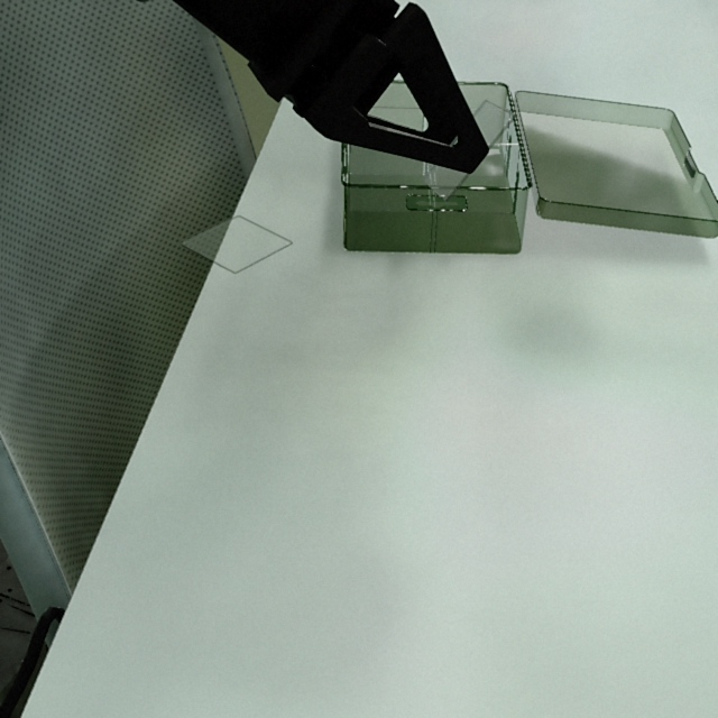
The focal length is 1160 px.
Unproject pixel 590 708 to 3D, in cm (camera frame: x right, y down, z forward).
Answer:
(9.1, 13.7, 45.6)

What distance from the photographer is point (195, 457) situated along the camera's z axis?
22.51 inches

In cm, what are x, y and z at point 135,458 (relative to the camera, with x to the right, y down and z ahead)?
(-11.0, 4.9, 57.0)

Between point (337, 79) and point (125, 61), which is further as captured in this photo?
point (125, 61)

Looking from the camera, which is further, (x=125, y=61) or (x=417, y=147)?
(x=125, y=61)

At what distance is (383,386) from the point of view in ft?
2.034

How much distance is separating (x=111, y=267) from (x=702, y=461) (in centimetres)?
43.1

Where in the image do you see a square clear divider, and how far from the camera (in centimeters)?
(239, 251), 72.4 centimeters

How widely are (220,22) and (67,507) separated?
39.3 centimetres

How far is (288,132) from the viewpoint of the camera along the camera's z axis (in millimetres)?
867

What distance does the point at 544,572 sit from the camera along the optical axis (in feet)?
1.685

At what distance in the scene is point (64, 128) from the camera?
0.744 meters

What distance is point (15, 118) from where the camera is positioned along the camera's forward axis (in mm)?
702

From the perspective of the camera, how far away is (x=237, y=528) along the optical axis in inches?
20.96

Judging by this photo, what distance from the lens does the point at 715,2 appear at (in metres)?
1.110

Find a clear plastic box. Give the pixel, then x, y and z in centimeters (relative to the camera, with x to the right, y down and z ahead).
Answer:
(619, 163), at (17.7, -13.3, 78.6)

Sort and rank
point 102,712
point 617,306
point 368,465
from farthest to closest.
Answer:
point 617,306, point 368,465, point 102,712

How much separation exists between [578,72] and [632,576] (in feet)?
1.865

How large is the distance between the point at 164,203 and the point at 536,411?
14.11 inches
